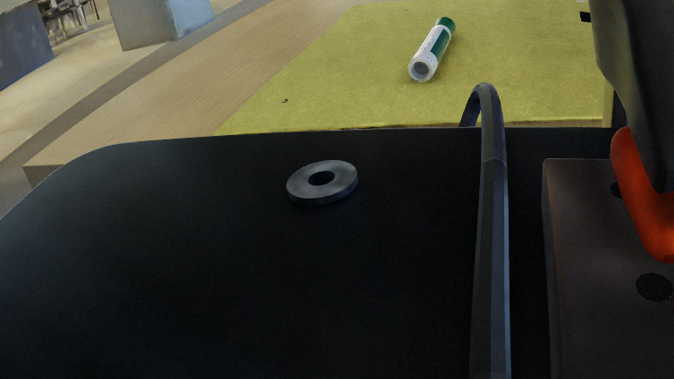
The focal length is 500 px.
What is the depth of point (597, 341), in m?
0.060
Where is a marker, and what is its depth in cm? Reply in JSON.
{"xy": [428, 52], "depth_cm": 33.3}
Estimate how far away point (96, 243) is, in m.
0.117
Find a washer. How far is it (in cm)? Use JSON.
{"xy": [330, 192], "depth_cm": 11.7}
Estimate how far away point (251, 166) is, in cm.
14.0
